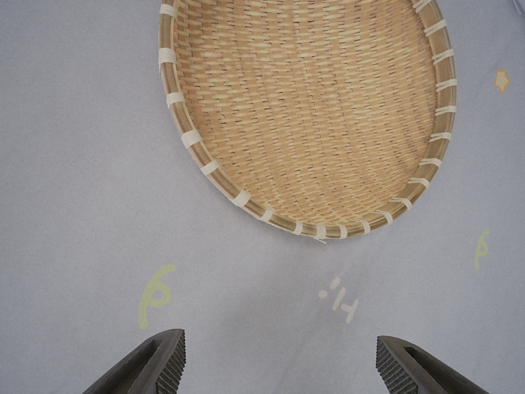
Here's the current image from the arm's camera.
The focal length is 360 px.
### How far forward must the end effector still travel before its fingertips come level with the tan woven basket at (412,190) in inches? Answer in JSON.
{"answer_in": 9.4}

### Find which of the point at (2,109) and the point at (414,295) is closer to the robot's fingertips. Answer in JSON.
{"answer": "point at (2,109)"}

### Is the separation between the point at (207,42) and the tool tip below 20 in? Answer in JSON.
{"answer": true}

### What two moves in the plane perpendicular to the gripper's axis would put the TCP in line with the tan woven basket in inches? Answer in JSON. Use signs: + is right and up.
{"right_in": 5.3, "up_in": 0.7}

